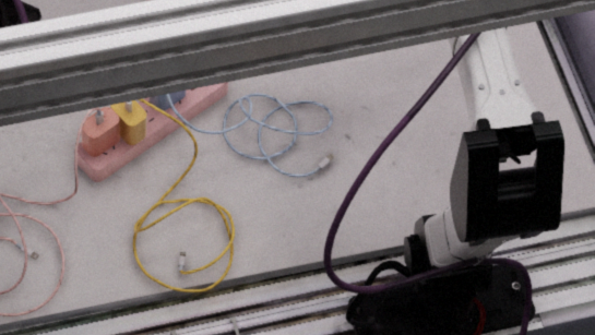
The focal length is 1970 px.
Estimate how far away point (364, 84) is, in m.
2.356
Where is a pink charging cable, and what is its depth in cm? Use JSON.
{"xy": [33, 253], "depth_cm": 220.2}
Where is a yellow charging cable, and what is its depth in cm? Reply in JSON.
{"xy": [181, 258], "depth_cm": 220.4}
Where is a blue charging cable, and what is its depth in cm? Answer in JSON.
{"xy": [328, 159], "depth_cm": 227.7}
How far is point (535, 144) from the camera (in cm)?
182.8
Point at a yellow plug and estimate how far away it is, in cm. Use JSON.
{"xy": [134, 124], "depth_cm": 222.7}
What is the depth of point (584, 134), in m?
2.359
